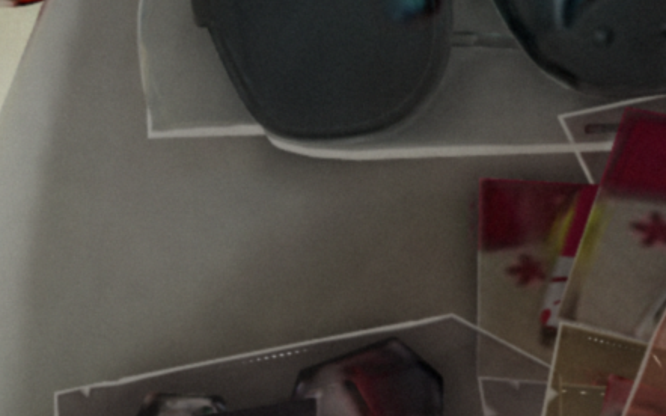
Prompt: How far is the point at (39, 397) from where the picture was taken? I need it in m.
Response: The point at (39, 397) has a depth from the camera of 0.44 meters.

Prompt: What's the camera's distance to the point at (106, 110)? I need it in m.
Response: The point at (106, 110) lies at roughly 0.44 meters from the camera.

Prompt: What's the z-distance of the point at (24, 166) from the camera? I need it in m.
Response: The camera sees the point at (24, 166) at a depth of 0.45 meters.

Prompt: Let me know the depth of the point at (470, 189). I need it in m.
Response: The distance from the camera to the point at (470, 189) is 0.42 meters.

